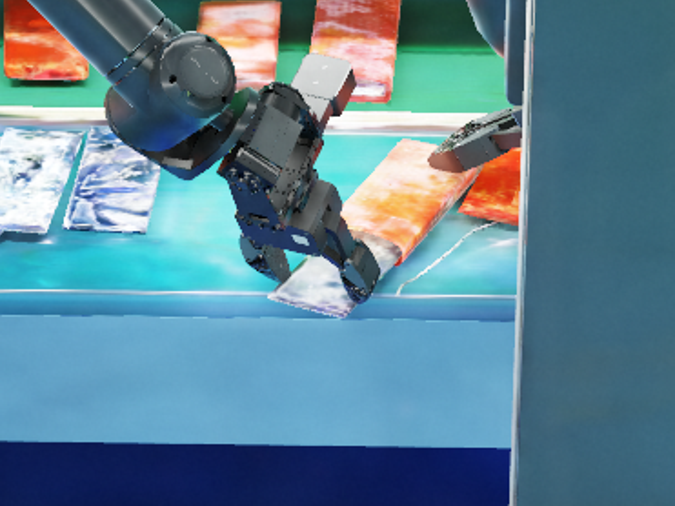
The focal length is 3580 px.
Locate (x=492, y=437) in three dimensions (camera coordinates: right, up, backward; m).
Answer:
(0.190, -0.227, -4.402)

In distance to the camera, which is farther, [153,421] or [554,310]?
[153,421]

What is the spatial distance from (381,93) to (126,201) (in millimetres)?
333

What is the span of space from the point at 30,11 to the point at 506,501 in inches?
36.25

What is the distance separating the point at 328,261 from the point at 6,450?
1.119 meters

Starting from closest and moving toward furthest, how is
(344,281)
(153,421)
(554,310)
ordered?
(554,310) → (344,281) → (153,421)

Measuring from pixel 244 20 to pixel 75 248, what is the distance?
0.459 metres

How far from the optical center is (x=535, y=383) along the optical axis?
304.8cm

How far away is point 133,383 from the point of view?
450.5 cm

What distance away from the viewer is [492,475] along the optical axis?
4332 mm

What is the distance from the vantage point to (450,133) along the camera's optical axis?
358.8 cm

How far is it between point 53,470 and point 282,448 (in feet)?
0.922

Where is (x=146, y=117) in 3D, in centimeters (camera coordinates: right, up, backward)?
(-16.4, 11.6, -306.9)

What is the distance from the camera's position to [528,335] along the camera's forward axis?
3.023m

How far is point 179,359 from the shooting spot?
4552 millimetres

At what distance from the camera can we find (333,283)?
3.323 m

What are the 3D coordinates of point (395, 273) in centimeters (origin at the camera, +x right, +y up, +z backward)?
(5.5, -2.0, -335.9)

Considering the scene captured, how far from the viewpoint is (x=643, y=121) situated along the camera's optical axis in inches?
114.68

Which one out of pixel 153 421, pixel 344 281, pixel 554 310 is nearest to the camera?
pixel 554 310

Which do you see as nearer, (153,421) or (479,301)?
(479,301)

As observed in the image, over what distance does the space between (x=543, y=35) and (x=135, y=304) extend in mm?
624

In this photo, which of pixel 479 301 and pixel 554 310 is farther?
pixel 479 301

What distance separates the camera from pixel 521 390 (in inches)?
120.23
